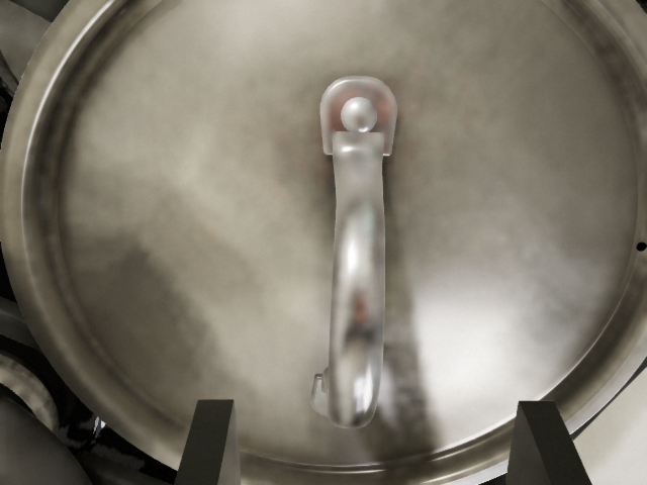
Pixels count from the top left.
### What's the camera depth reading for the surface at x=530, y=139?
17.3 centimetres

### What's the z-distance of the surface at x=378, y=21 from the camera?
16.2 centimetres

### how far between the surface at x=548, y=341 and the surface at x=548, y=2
9.9 centimetres

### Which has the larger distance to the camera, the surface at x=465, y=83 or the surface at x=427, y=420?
the surface at x=427, y=420

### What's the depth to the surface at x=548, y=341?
20.5 centimetres

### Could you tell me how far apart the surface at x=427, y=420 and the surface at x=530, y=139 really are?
9.8 centimetres

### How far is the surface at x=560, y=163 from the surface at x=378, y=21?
6.2 centimetres

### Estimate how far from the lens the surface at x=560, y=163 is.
17.7 centimetres

